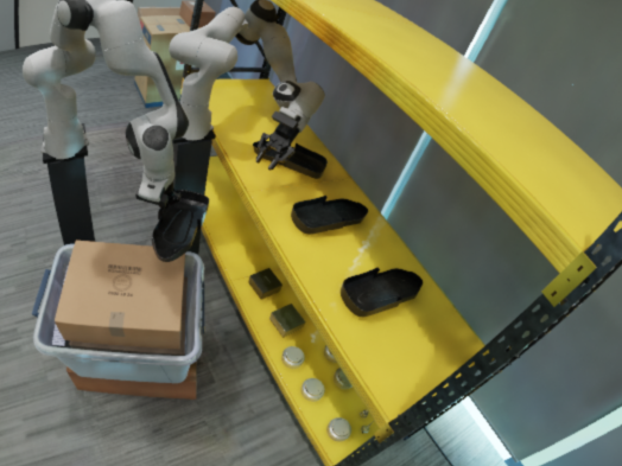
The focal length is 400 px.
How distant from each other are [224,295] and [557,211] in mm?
1742

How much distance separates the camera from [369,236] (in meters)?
1.479

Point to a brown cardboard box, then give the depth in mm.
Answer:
[97,276], 1243 mm

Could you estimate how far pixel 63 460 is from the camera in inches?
48.51

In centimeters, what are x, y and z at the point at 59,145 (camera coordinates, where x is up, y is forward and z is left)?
(30.7, 118.6, 87.0)

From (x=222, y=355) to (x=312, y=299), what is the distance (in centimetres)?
81.5

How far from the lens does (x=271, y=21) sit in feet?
4.681

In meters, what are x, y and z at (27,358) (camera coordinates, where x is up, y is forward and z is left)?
(-0.541, 1.471, 1.315)

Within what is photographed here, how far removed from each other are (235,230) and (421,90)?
1.496 meters

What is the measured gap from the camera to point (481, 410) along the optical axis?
1.718 m

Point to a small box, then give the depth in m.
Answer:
(289,321), 1.693 m

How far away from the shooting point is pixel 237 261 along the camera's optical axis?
192.4 cm

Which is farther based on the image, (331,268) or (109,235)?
(109,235)

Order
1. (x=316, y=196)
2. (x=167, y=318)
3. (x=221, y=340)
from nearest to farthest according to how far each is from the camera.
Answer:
1. (x=167, y=318)
2. (x=316, y=196)
3. (x=221, y=340)

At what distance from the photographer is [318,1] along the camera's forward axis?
1029 millimetres

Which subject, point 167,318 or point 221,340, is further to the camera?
point 221,340

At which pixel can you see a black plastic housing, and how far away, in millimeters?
(182,235), 1204 millimeters

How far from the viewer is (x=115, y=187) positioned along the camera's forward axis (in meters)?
2.352

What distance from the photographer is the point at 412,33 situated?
108.1cm

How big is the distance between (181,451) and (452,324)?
118.9cm
